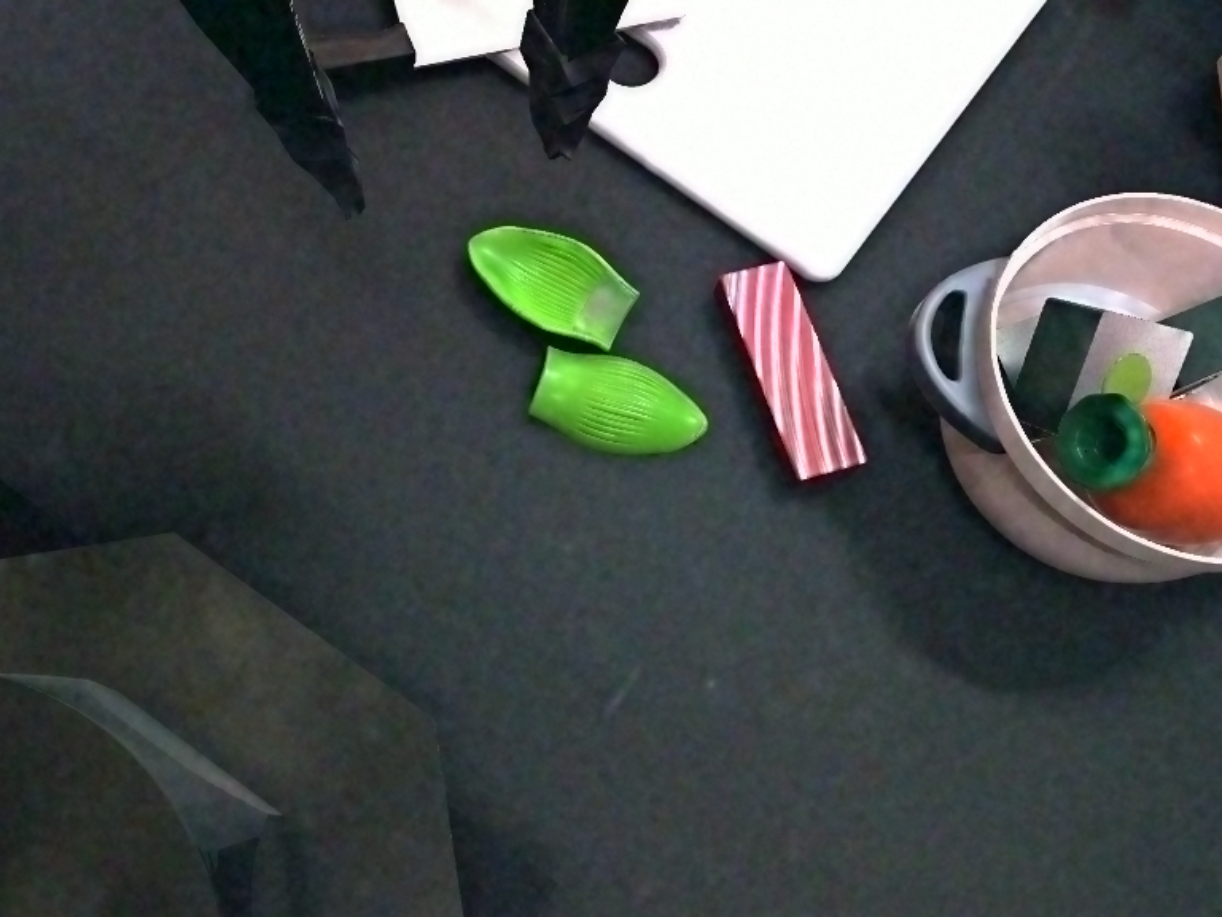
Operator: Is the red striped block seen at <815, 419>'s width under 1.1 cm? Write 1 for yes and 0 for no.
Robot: 0
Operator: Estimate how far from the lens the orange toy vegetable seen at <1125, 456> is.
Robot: The orange toy vegetable seen at <1125, 456> has a depth from the camera of 27.3 cm.
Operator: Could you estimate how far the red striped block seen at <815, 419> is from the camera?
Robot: The red striped block seen at <815, 419> sits 33.9 cm from the camera.
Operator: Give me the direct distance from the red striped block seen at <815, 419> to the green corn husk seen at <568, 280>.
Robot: The straight-line distance between the red striped block seen at <815, 419> and the green corn husk seen at <568, 280> is 9.4 cm.
